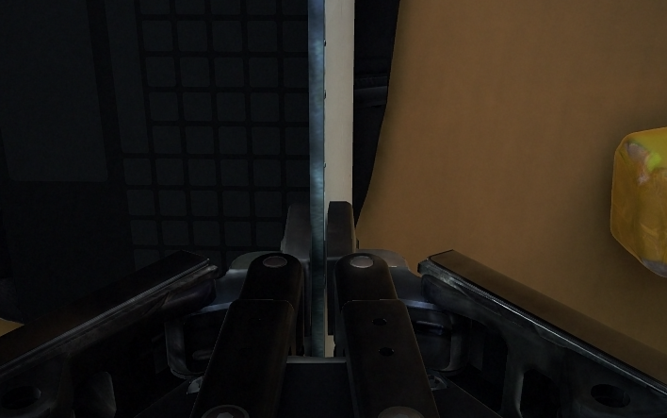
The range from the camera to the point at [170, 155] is 385 mm.
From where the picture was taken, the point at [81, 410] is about 139 mm away.
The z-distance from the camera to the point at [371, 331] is 122 mm.
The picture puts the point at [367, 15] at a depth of 360 mm.
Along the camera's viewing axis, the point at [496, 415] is 113 mm out.
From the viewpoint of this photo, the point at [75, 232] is 405 mm away.
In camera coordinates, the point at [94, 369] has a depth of 129 mm.
